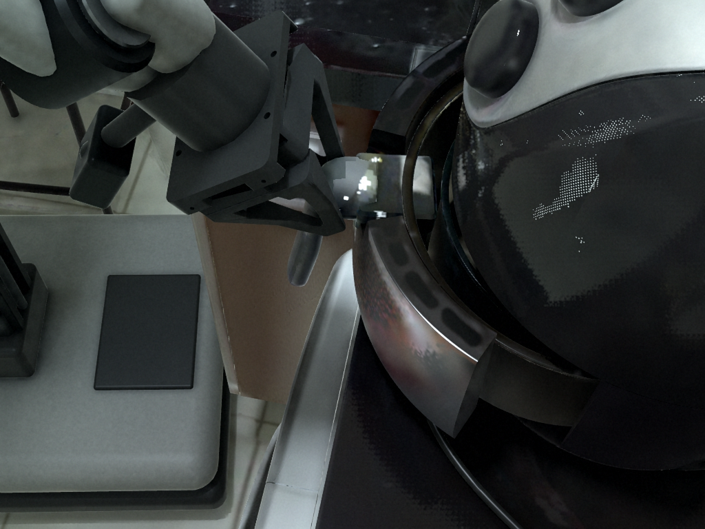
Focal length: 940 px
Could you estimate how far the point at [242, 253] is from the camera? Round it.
~102 centimeters
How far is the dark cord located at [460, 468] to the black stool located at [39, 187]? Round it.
~132 centimeters
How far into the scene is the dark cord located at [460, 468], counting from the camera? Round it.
~57 centimeters
